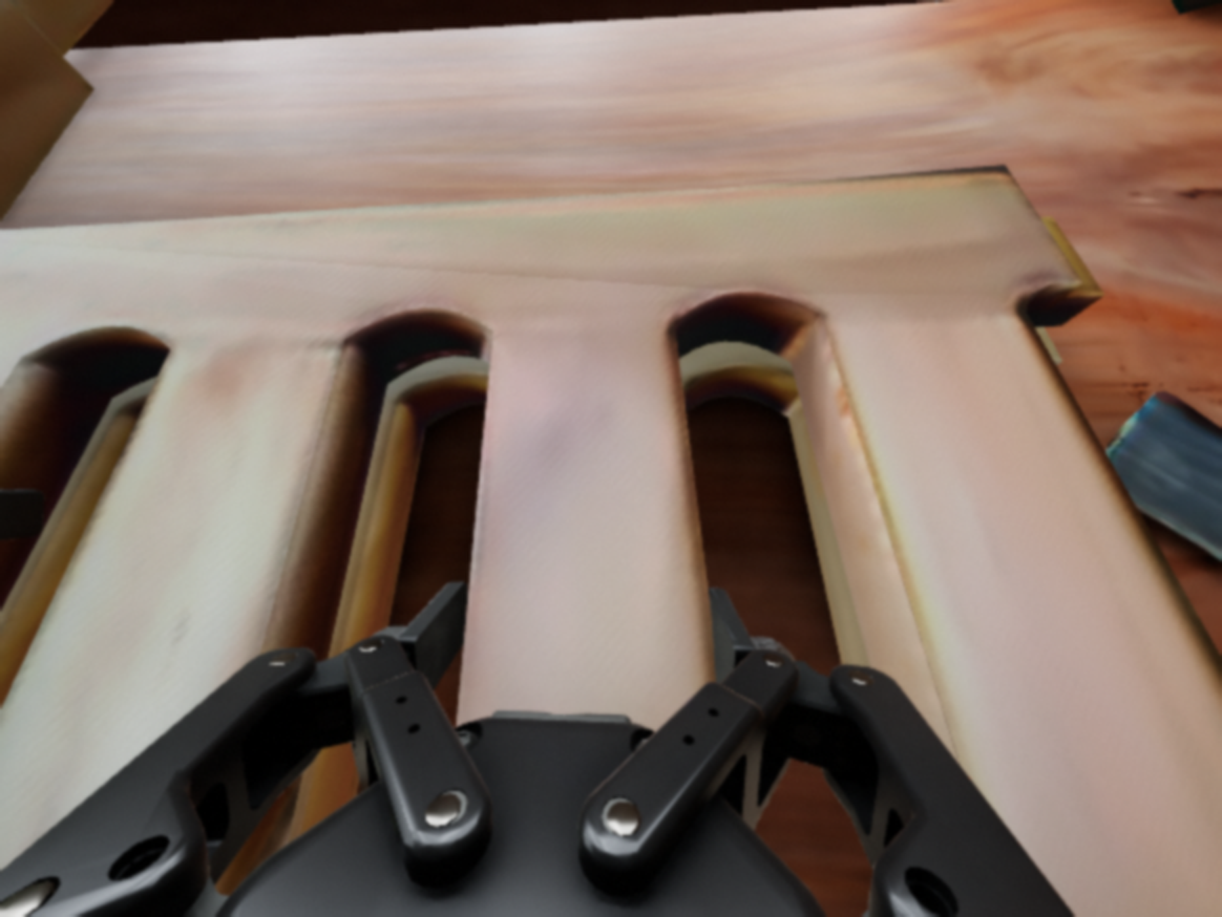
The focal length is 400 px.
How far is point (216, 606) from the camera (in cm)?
14.2
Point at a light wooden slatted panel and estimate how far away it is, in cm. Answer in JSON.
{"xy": [377, 526], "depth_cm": 19.4}
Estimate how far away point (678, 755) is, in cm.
6.9
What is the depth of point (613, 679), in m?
0.129
